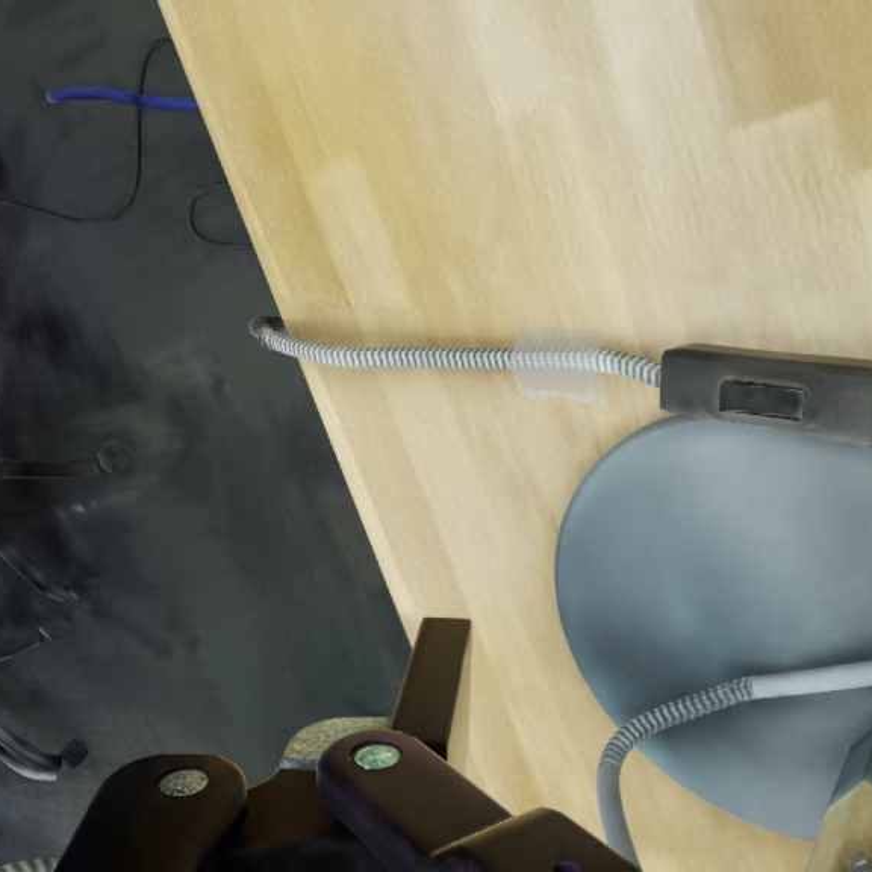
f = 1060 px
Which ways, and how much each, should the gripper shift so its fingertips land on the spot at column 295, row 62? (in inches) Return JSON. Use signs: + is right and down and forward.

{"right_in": -5, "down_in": -4, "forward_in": 7}

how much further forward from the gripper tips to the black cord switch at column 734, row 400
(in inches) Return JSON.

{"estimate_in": 5}

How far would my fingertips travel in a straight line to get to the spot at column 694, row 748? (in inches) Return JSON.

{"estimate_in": 8}

